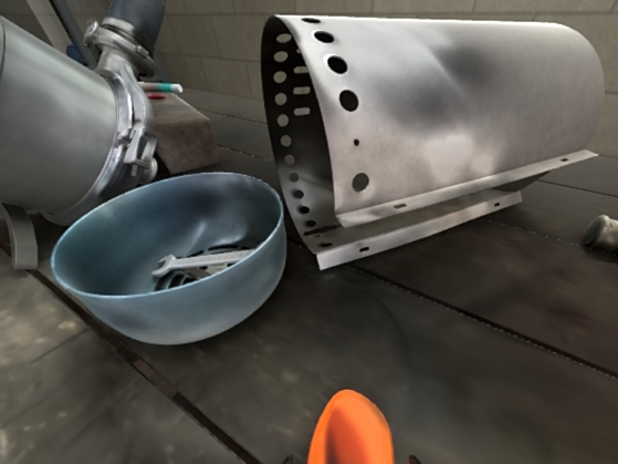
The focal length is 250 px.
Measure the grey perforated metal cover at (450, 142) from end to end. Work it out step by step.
True size ≈ 31.9 cm
Edge pixels: (270, 142), (588, 142)
Apparent size = 588 − 270 = 318 px
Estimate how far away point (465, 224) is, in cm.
29.2
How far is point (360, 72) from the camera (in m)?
0.142
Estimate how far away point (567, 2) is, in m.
0.801
